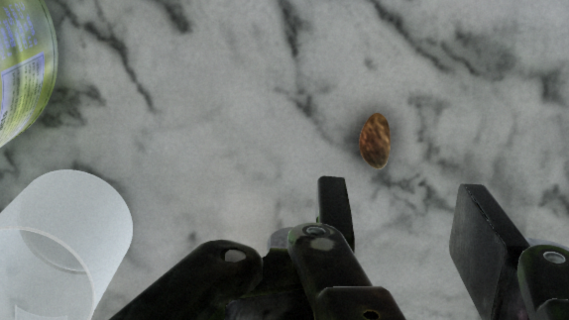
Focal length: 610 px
From the camera's point of view, which is nearer: the spot at (502, 299) or the almond at (371, 155)? the spot at (502, 299)
From the camera's point of view, which is nearer: the small clear cup at (74, 236) or the spot at (126, 287)? the small clear cup at (74, 236)
From the camera's point of view, which is nearer: the spot at (227, 266) or the spot at (383, 131)? the spot at (227, 266)
From the camera's point of view, which is nearer: the spot at (531, 257) or the spot at (165, 268)? the spot at (531, 257)
How far into the scene is the spot at (354, 160), counting from the camera? 0.234 meters
Let me check the distance from the spot at (383, 131) to the almond at (371, 155). 0.010 meters
